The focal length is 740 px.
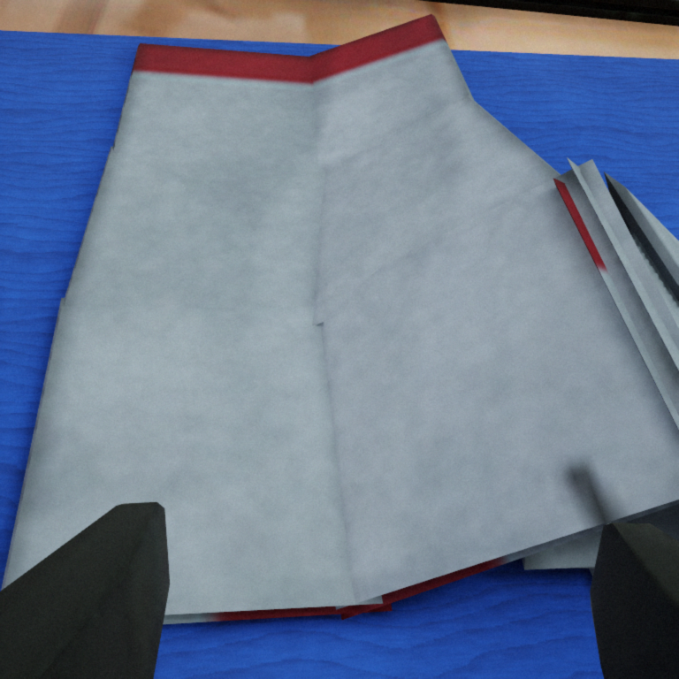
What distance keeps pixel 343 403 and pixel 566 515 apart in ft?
0.21

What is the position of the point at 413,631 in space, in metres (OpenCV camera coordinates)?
(0.016, 0.065, 0.166)

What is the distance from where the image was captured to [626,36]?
578mm

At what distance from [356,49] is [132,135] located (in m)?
0.11

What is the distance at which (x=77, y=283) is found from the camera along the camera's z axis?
213 millimetres

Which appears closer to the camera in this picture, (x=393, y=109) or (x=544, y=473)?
(x=544, y=473)

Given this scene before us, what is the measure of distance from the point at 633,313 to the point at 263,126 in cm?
17.2

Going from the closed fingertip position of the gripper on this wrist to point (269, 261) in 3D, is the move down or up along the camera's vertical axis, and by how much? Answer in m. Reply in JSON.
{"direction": "up", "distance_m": 0.047}

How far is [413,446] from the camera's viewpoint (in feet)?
0.56

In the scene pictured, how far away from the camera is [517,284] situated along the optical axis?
18.0cm

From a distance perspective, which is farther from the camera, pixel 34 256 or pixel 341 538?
pixel 34 256

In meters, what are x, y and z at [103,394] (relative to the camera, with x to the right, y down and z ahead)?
(-0.060, 0.014, 0.188)

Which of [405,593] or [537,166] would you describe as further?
[537,166]

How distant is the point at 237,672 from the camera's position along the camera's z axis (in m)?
0.16

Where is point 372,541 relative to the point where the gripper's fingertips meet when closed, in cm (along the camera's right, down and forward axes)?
(0.3, 2.2, 8.9)

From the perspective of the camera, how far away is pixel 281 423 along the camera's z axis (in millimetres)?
188

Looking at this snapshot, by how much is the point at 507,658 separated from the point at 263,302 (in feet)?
0.37

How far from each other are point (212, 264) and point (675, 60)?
0.920ft

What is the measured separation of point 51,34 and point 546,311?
259mm

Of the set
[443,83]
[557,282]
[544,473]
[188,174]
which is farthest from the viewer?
[443,83]

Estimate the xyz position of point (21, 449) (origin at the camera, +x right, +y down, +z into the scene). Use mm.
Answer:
(-79, 27, 185)

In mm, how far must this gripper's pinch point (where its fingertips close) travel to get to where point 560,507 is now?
81

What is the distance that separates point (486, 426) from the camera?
0.16 metres

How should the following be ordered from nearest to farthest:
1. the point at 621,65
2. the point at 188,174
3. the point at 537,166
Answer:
the point at 537,166 < the point at 188,174 < the point at 621,65

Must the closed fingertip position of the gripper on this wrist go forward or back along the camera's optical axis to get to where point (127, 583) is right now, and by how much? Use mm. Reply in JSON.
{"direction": "back", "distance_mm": 16}

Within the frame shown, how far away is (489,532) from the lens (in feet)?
0.50

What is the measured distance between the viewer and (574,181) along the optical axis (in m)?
0.19
